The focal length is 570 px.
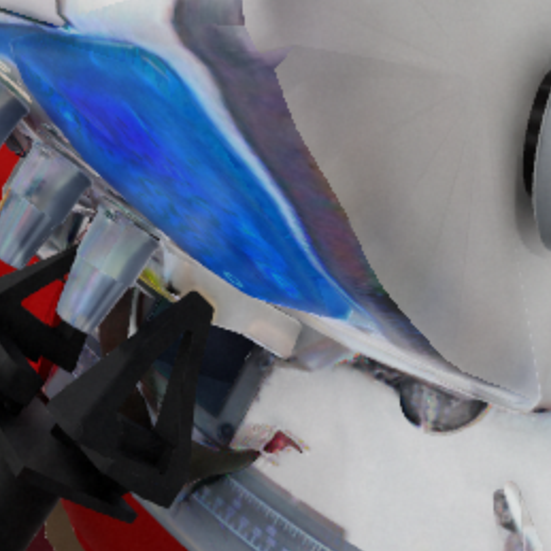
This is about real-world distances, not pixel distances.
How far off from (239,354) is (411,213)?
366mm

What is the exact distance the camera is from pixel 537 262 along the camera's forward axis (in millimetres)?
170

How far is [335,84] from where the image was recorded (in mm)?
72

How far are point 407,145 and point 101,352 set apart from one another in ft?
1.102

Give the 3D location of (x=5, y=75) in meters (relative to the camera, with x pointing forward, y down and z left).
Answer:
(0.174, -0.061, 0.096)

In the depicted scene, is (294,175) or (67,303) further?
(67,303)

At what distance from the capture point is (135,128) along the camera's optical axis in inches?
4.50

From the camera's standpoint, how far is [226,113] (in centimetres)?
8.0

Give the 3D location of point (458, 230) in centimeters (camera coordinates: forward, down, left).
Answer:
(11.7, -0.9, -3.9)

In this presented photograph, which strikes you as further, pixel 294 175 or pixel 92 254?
pixel 92 254

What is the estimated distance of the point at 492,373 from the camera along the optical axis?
15.3cm

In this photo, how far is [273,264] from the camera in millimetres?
127

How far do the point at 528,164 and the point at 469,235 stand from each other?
0.033 m

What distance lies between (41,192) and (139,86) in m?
0.101

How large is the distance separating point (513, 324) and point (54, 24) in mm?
135

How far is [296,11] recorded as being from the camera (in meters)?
0.063

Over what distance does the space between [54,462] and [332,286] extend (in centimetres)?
16.6

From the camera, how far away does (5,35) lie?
146mm

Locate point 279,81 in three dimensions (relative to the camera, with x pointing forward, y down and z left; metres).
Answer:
(0.067, -0.023, 0.000)

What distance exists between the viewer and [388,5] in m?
0.078
